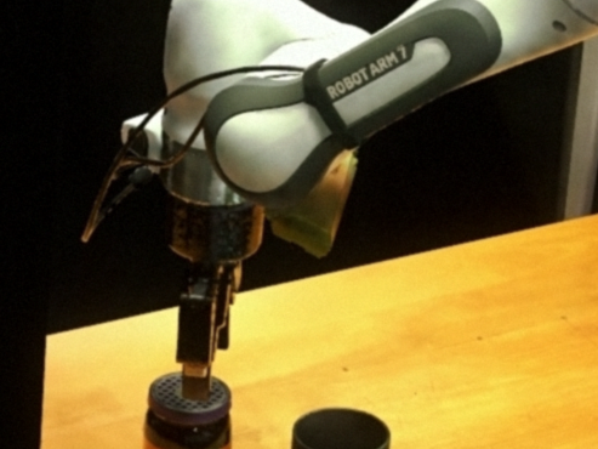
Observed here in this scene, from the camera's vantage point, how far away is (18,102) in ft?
9.668

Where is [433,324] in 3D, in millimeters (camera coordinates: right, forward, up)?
(117, 4259, -87)

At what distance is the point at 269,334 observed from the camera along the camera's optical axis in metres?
4.224

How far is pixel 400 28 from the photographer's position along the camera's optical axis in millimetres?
3534

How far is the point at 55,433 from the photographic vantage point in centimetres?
405.8

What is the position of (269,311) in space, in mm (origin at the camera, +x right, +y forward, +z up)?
(-25, 4259, -75)

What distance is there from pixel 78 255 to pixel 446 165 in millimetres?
430

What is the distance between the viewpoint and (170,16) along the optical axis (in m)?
3.704

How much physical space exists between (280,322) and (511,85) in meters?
0.515

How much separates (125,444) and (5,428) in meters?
0.996

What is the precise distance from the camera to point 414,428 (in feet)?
13.469

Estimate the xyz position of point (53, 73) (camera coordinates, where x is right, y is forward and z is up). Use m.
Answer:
(-0.146, 2.916, 0.090)

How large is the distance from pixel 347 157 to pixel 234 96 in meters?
0.243

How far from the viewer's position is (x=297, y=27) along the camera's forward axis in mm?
3674

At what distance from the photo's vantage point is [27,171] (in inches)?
116.62

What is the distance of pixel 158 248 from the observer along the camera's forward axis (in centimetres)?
456.9

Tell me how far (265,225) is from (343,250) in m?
0.096

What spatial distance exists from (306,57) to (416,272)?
71.8cm
